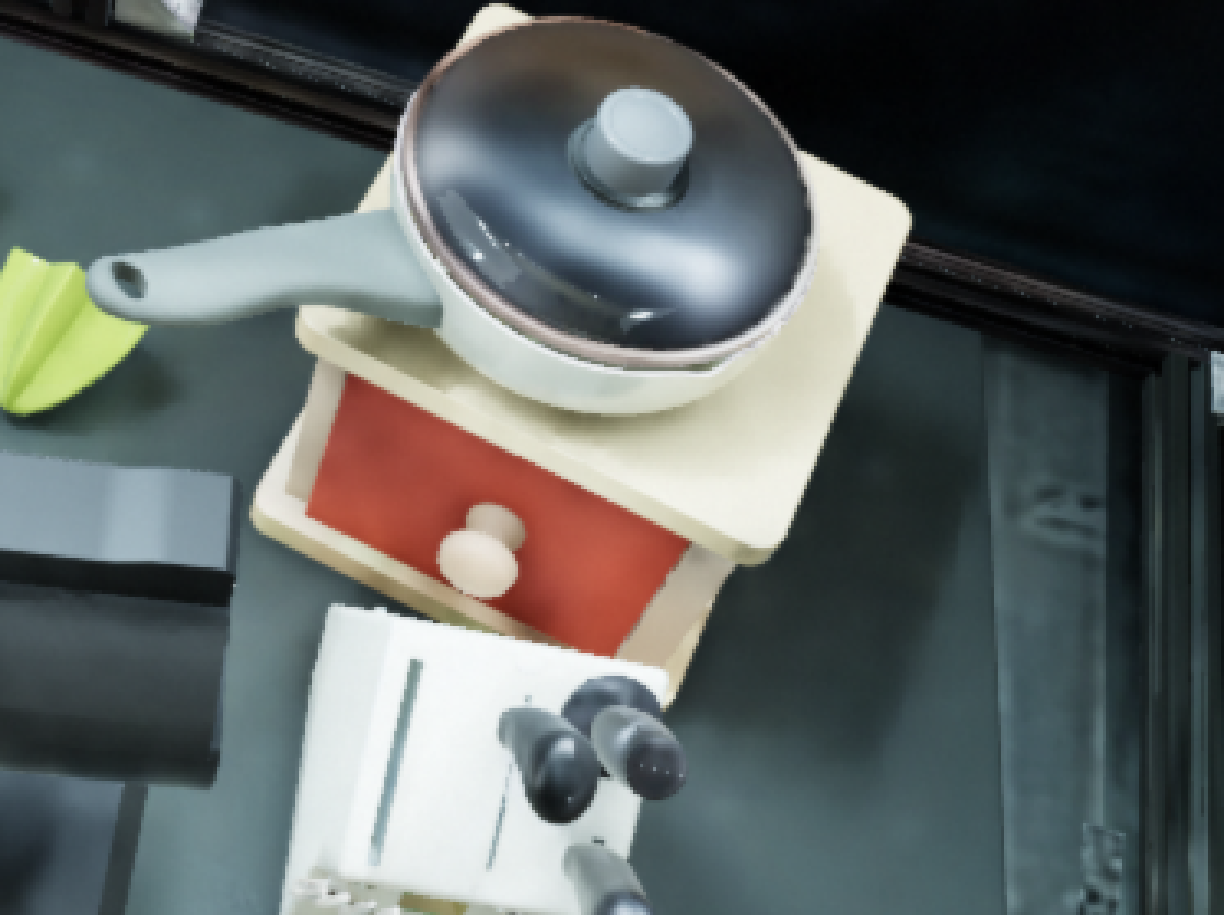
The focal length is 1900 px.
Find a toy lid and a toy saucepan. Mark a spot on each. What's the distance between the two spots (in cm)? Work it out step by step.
Toy lid: pixel (559, 149), depth ≈ 50.9 cm
Toy saucepan: pixel (385, 283), depth ≈ 49.6 cm
Difference across the image ≈ 6.1 cm
Depth difference = 50.9 − 49.6 = 1.3 cm
Total distance = √(difference across the image² + depth difference²) = √(6.1² + 1.3²) = 6.2 cm
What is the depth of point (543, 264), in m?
0.49
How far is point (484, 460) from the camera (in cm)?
55.4
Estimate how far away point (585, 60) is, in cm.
52.6
